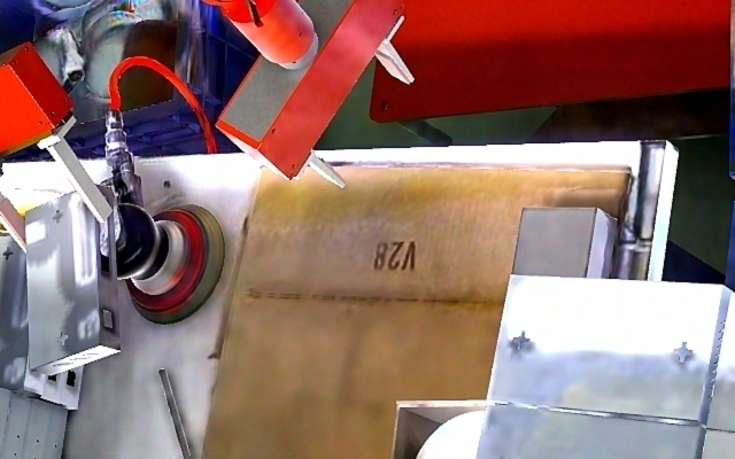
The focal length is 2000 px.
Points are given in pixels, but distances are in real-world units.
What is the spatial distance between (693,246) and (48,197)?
74.8 cm

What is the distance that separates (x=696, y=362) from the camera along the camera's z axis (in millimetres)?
1297

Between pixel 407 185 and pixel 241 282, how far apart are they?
0.661 ft

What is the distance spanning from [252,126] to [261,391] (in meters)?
0.48

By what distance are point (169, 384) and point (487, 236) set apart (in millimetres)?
373

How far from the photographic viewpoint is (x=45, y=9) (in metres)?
2.98

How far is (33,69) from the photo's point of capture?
6.011ft

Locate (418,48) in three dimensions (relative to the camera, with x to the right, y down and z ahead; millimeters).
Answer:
(59, -208, 2306)

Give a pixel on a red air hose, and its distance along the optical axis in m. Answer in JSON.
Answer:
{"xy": [137, 60], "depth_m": 2.147}

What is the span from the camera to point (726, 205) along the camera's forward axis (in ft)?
7.62

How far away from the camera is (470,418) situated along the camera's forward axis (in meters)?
1.60

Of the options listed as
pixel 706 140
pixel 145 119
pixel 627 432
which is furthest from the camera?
pixel 145 119

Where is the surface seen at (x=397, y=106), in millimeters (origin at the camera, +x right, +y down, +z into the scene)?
(35, -142, 2299)

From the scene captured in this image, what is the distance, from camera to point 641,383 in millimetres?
1315

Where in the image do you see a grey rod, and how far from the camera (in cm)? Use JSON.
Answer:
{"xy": [185, 454], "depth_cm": 191.8}

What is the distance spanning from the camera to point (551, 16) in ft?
7.25

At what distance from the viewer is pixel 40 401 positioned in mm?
2000

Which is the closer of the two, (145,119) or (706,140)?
(706,140)

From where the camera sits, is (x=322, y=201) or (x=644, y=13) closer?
(x=322, y=201)
